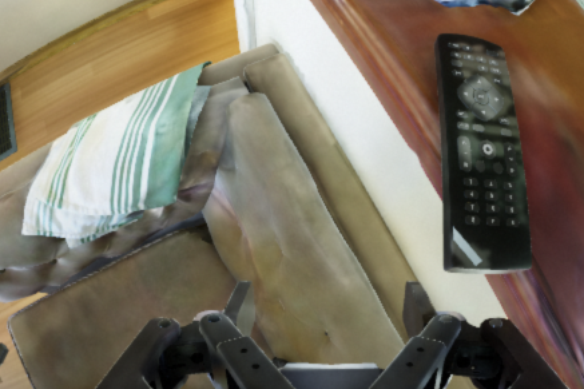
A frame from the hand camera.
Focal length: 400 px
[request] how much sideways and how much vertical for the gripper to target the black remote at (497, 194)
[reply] Move 9.9 centimetres right and 4.4 centimetres up to align with the black remote at (497, 194).
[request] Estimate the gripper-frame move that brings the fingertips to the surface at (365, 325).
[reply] Shift 5.5 centimetres right, 20.3 centimetres down and 30.9 centimetres forward.
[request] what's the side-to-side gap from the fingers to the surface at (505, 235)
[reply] That's 10.1 centimetres right.
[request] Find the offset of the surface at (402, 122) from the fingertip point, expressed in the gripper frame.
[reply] You'd move 5.4 centimetres right, 8.2 centimetres up and 10.1 centimetres forward.
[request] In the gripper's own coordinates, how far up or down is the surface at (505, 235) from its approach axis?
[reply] The surface at (505, 235) is 2.2 centimetres up.
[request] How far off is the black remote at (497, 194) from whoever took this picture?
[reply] The camera is 21.8 centimetres from the black remote at (497, 194).
